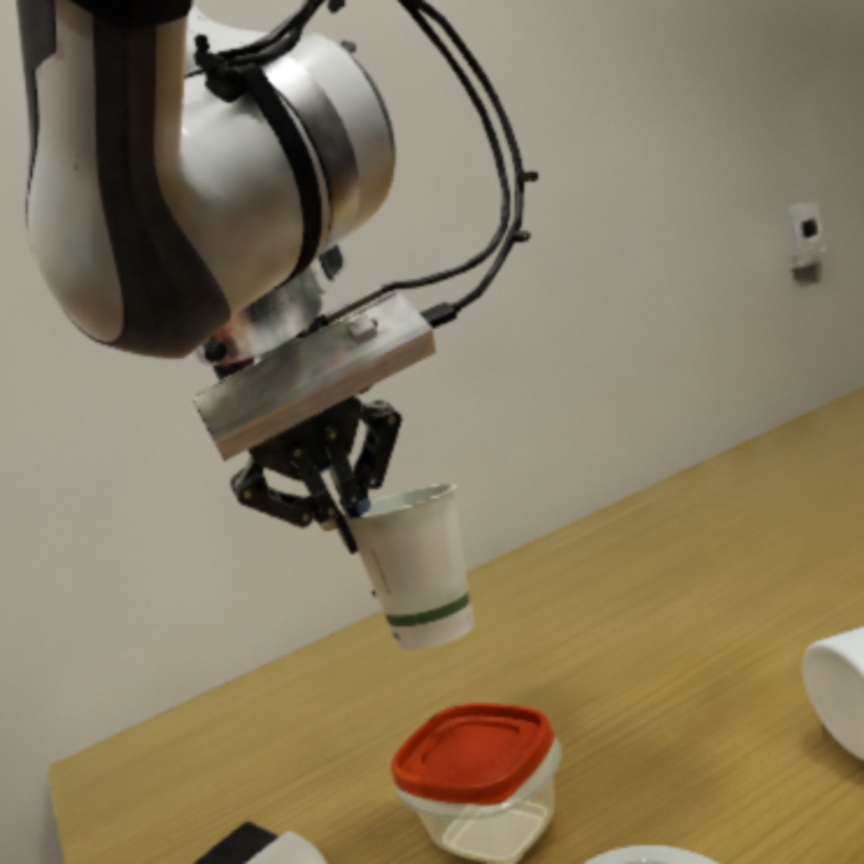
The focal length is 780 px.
How wide is the white cup, so I know how far to open the claw? I need it in cm. Just the number.

7.1

